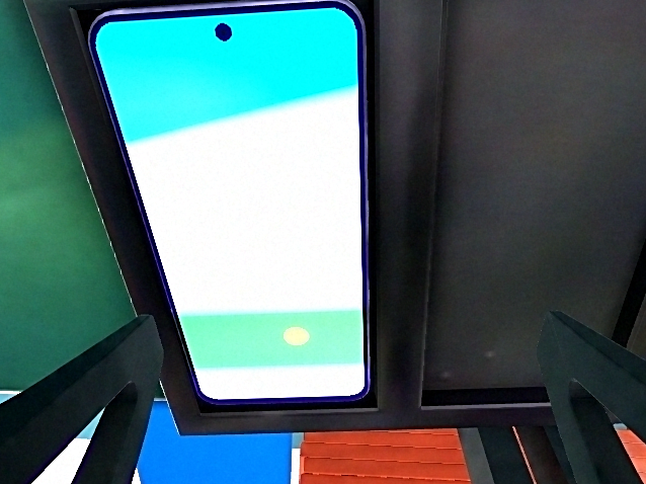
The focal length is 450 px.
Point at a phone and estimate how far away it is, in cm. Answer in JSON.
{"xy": [256, 216], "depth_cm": 14.9}
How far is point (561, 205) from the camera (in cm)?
15.8
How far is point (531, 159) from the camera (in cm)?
15.0
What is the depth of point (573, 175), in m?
0.152
